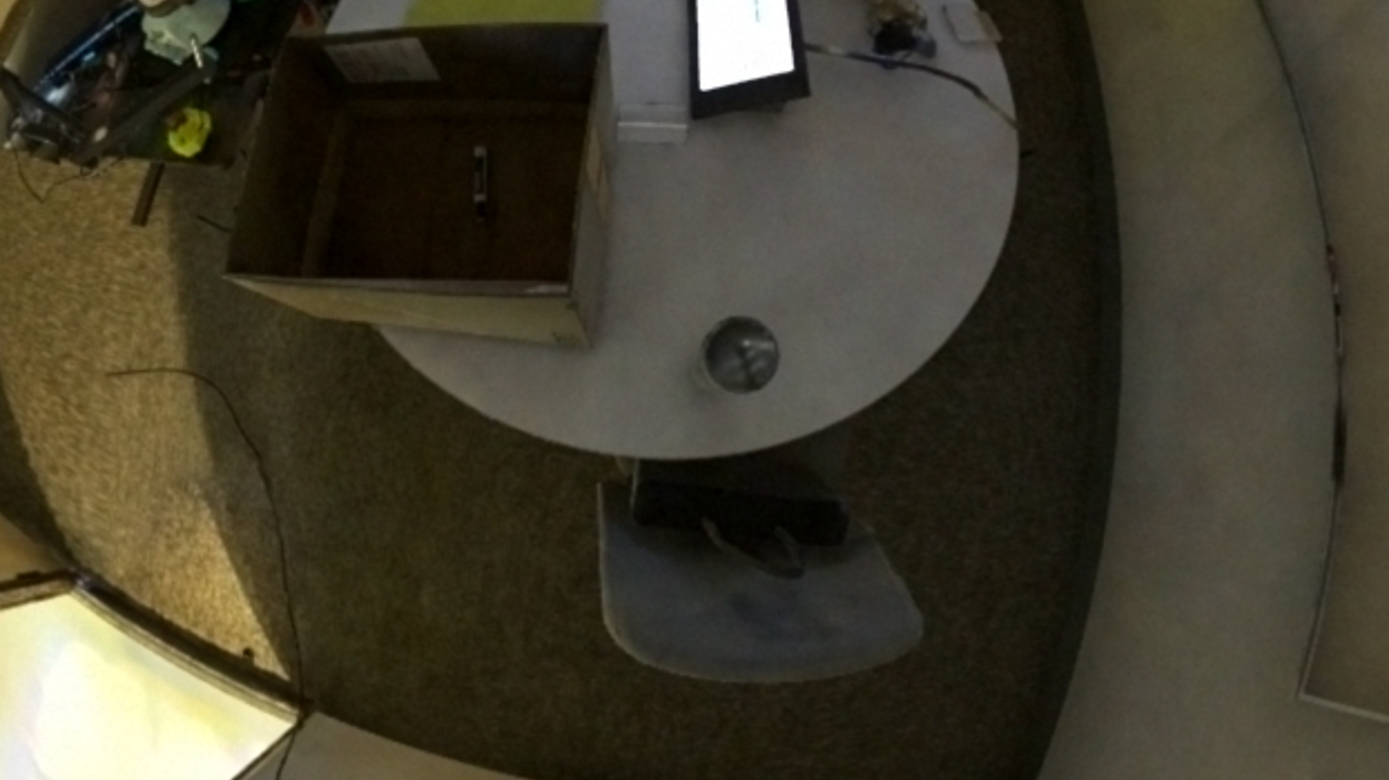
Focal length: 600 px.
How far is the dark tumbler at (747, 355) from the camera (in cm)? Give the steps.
Physical span ≈ 9.2 cm
Edge pixels: (695, 355), (779, 355)
Apparent span = 779 - 695 = 84 px
Depth = focal length × physical span / apparent span = 600 × 9.2 / 84 = 65.7 cm
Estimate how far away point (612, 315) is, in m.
0.876
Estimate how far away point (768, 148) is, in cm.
93.5
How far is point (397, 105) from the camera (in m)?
0.864
